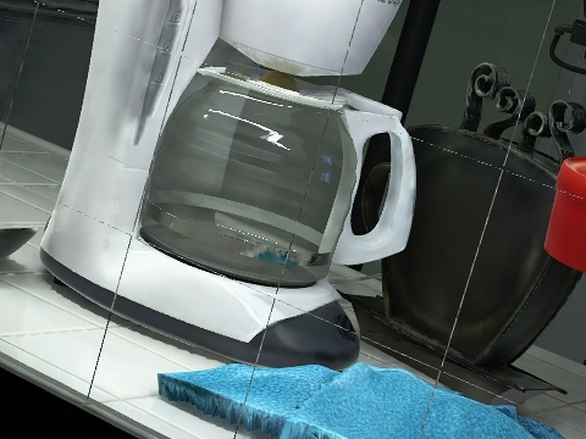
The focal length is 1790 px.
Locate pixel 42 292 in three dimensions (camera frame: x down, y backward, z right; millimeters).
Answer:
(54, -1319, -185)

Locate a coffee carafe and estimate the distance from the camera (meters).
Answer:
(247, 224), 1.271 meters

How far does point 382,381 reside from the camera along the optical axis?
1.20 meters

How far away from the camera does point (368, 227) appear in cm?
146.8

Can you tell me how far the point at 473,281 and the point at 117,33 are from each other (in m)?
0.33

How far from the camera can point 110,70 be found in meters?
1.29

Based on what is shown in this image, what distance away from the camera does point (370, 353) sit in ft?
4.65

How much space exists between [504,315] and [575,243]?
16.9 centimetres

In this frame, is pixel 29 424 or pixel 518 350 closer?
pixel 29 424

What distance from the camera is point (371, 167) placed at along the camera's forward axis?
2.37m

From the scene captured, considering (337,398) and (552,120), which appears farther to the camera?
(552,120)

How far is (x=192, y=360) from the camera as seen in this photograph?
49.32 inches

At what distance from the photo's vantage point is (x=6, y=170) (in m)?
1.72

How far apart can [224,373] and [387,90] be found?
4.000ft

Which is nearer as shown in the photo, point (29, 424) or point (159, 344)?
point (29, 424)

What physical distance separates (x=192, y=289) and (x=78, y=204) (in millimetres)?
114

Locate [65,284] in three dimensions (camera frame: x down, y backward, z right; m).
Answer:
(0.049, -1.351, -0.172)

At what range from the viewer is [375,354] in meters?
1.42
